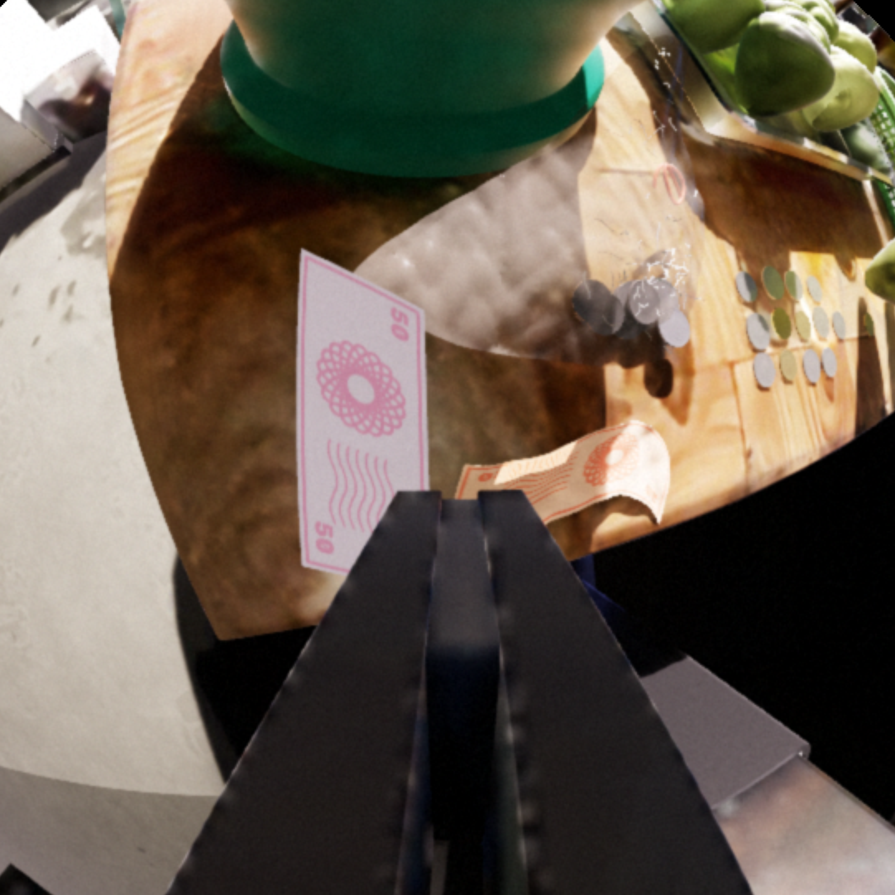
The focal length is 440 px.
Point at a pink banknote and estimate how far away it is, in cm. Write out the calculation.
Position in the image: (382, 378)
Endpoints: (296, 411), (426, 411)
Size in the image = 426 - 296 = 130 px
Physical size ~ 6.7 cm
Distance from the camera = focal length * physical size / size in the image = 440 * 6.7 / 130 = 22.7 cm
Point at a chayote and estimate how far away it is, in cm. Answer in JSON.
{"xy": [751, 101], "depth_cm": 18.3}
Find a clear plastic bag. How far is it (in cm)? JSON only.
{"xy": [598, 293], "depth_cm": 20.3}
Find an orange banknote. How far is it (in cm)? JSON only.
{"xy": [576, 465], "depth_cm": 22.2}
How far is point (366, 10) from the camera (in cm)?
9.4
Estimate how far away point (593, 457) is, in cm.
22.7
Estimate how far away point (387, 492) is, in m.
0.22
